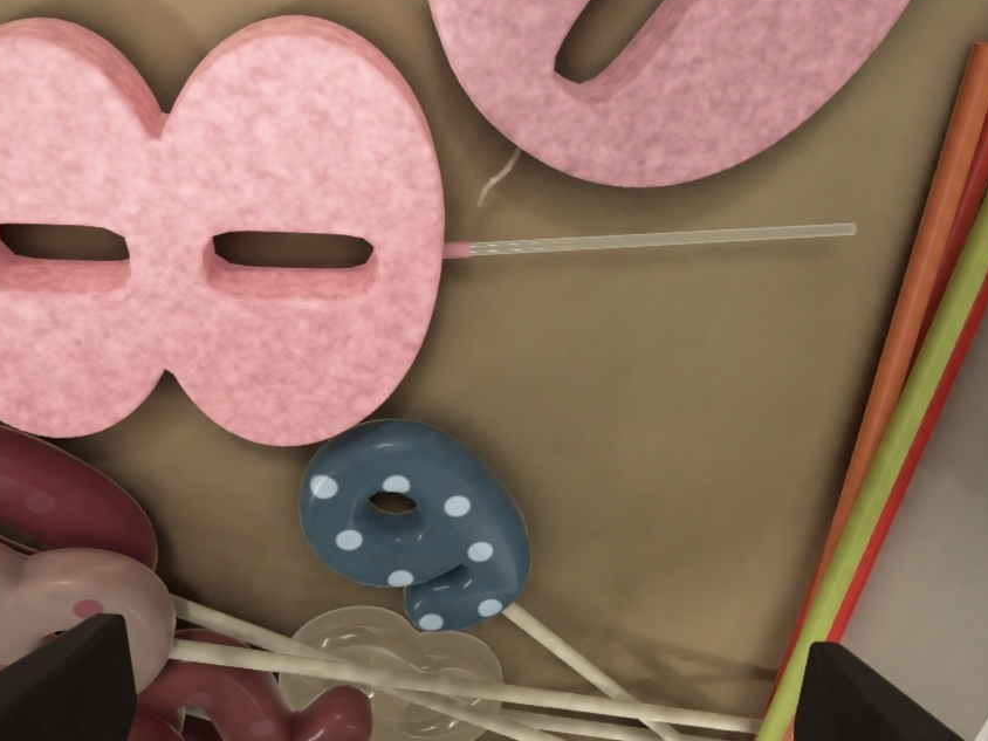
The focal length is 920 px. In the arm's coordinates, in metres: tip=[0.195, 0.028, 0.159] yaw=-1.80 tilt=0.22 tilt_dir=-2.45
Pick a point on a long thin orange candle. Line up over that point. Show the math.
Long thin orange candle: at (958, 158)
Spot straight below the gripper: (423, 356)
Gap right in the picture ≈ 0.087 m
Gap up in the picture ≈ 0.037 m
Picture right, in the arm's axes = (cos(yaw), sin(yaw)) = (cos(-1.80), sin(-1.80)) = (-0.227, -0.974)
Picture up, in the arm's axes = (-sin(yaw), cos(yaw)) = (0.974, -0.227)
Move = gap right × picture right + gap up × picture up = 0.087 × (-0.227, -0.974) + 0.037 × (0.974, -0.227) = (0.016, -0.093) m
New position = tip + move = (0.195, 0.028) + (0.016, -0.093) = (0.211, -0.065) m
Distance to move = √(0.016² + (-0.093)²) = 0.094 m
Lined up already (within 0.02 m)? 0.094 ≥ 0.02, so no
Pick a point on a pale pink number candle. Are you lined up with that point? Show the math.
Pale pink number candle: at (724, 76)
Spot straight below the gripper: (423, 356)
Gap right in the picture ≈ 0.041 m
Gap up in the picture ≈ 0.052 m
Picture right, in the arm's axes = (cos(yaw), sin(yaw)) = (cos(-1.80), sin(-1.80)) = (-0.227, -0.974)
Picture up, in the arm's axes = (-sin(yaw), cos(yaw)) = (0.974, -0.227)
Move = gap right × picture right + gap up × picture up = 0.041 × (-0.227, -0.974) + 0.052 × (0.974, -0.227) = (0.041, -0.052) m
New position = tip + move = (0.195, 0.028) + (0.041, -0.052) = (0.236, -0.024) m
Distance to move = √(0.041² + (-0.052)²) = 0.066 m
Lined up (within 0.02 m)? 0.066 ≥ 0.02, so no
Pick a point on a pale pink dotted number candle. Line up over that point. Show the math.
Pale pink dotted number candle: at (9, 603)
Spot straight below the gripper: (423, 356)
Gap right in the picture ≈ -0.065 m
Gap up in the picture ≈ -0.025 m
Picture right, in the arm's axes = (cos(yaw), sin(yaw)) = (cos(-1.80), sin(-1.80)) = (-0.227, -0.974)
Picture up, in the arm's axes = (-sin(yaw), cos(yaw)) = (0.974, -0.227)
Move = gap right × picture right + gap up × picture up = -0.065 × (-0.227, -0.974) + (-0.025) × (0.974, -0.227) = (-0.010, 0.069) m
New position = tip + move = (0.195, 0.028) + (-0.010, 0.069) = (0.185, 0.097) m
Distance to move = √((-0.010)² + 0.069²) = 0.070 m
Lined up already (within 0.02 m)? 0.070 ≥ 0.02, so no
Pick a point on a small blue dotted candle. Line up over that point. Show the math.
Small blue dotted candle: at (466, 541)
Spot straight below the gripper: (423, 356)
Gap right in the picture ≈ 0.007 m
Gap up in the picture ≈ -0.033 m
Picture right, in the arm's axes = (cos(yaw), sin(yaw)) = (cos(-1.80), sin(-1.80)) = (-0.227, -0.974)
Picture up, in the arm's axes = (-sin(yaw), cos(yaw)) = (0.974, -0.227)
Move = gap right × picture right + gap up × picture up = 0.007 × (-0.227, -0.974) + (-0.033) × (0.974, -0.227) = (-0.034, 0.001) m
New position = tip + move = (0.195, 0.028) + (-0.034, 0.001) = (0.161, 0.029) m
Distance to move = √((-0.034)² + 0.001²) = 0.034 m
Lined up already (within 0.02 m)? 0.034 ≥ 0.02, so no
